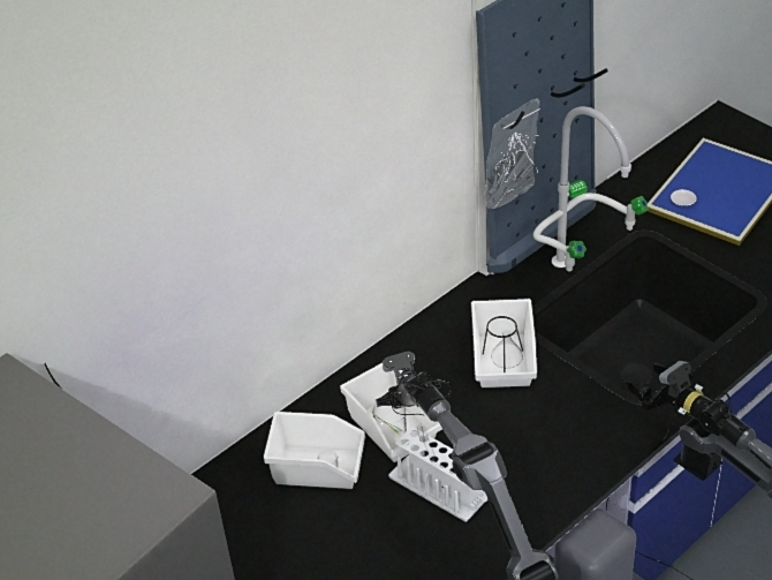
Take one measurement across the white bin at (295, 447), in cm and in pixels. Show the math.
Actual size: about 23.4 cm
Opposite edges: (266, 447), (361, 453)
Size in pixels = sqrt((361 - 266)^2 + (453 - 447)^2) = 95 px
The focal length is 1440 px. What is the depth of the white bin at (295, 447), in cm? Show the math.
Distance from the camera = focal length * actual size / size in pixels = 1440 * 23.4 / 95 = 354.7 cm
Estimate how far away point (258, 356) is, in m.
3.542
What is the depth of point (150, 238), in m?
3.065
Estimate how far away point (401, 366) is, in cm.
344.4
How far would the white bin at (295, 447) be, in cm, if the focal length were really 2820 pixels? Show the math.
Distance from the camera = focal length * actual size / size in pixels = 2820 * 23.4 / 95 = 694.6 cm
